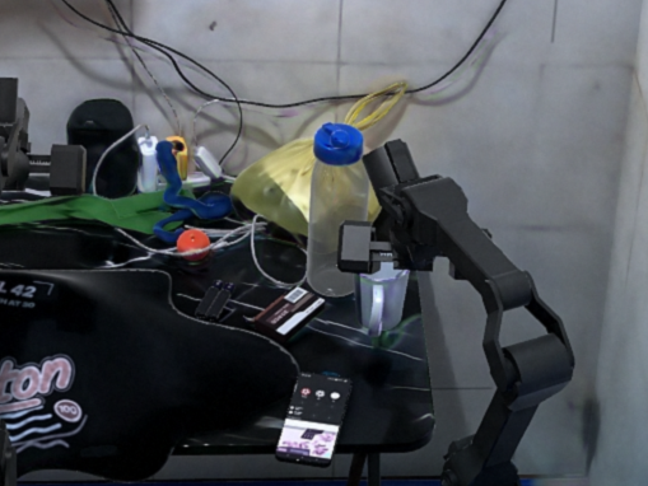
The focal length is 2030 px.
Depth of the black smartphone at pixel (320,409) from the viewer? It's 2.64 m away.
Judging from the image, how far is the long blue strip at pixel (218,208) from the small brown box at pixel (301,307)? They're about 0.25 m apart.
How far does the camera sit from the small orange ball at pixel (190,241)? About 2.87 m.
